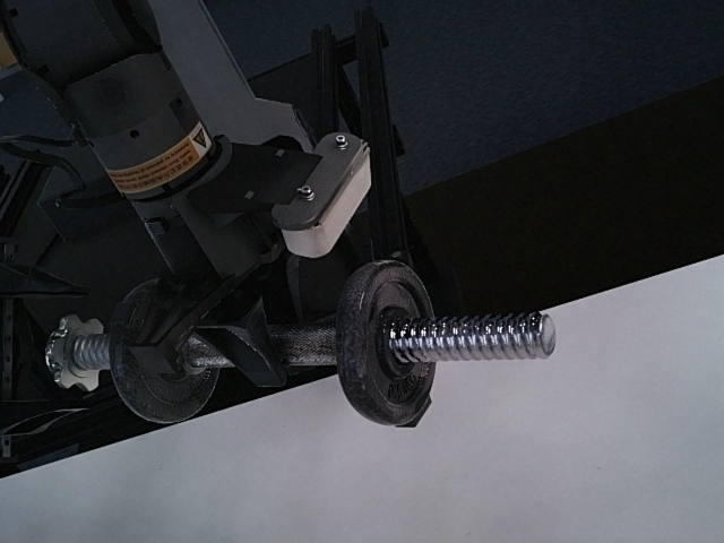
i need the depth for pixel (175, 316)
No need to be exact. Answer in a sentence. -> The depth at pixel (175, 316) is 0.53 metres.
Which of the two, the dumbbell bar seen at (536, 338) or the silver star nut seen at (91, 381), is further from the camera? Answer in a sentence. -> When the dumbbell bar seen at (536, 338) and the silver star nut seen at (91, 381) are compared by camera distance, the farther is the silver star nut.
Given the black plate seen at (410, 387) and pixel (464, 217), return the one closer to the camera. Answer in a sentence. -> From the camera's viewpoint, the closer of the black plate seen at (410, 387) and pixel (464, 217) is the black plate seen at (410, 387).
Identify whichever of pixel (529, 135) and pixel (586, 206) lies farther from the camera. Answer in a sentence. -> Between pixel (529, 135) and pixel (586, 206), the one lying at greater depth is pixel (529, 135).
